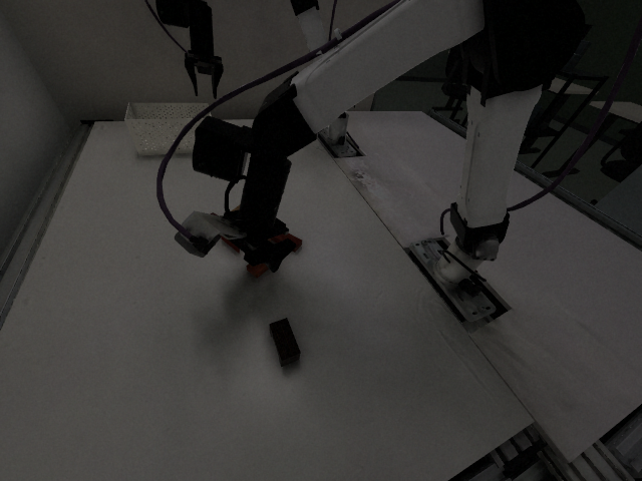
From where this photo was taken, how far away is the dark brown wood block at (286, 355)? Answer: About 36 centimetres
closest to cam between the point at (264, 148) and the point at (482, 300)? Answer: The point at (264, 148)
Compare the point at (226, 429) with the point at (233, 286): which one is closer to the camera? Answer: The point at (226, 429)
